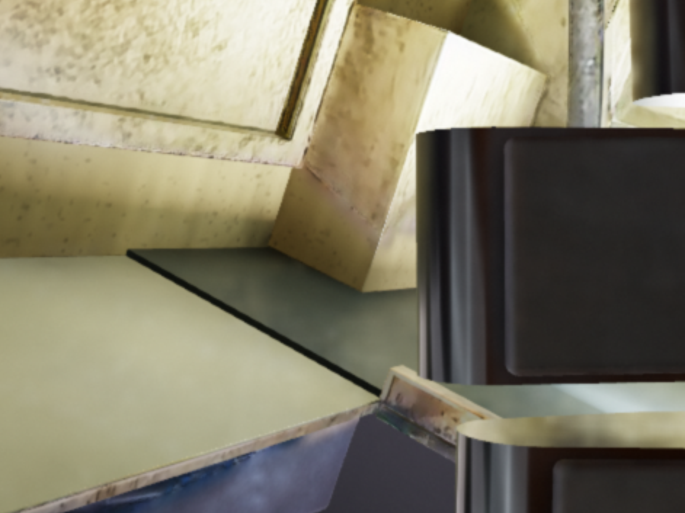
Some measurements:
How far is the spot at 343,77 from me, looking through this camera? In cm, please.

101.2

Distance of the spot at 578,66 from the lens? In cm, please.

103.9

Depth to the spot at 563,205, please. In cm, please.

10.0

Estimate how far from the lens the spot at 287,18 is. In cm, please.

94.7

Which is nearer to the camera, would you say: the spot at 486,225 or the spot at 227,507?

spot at 486,225

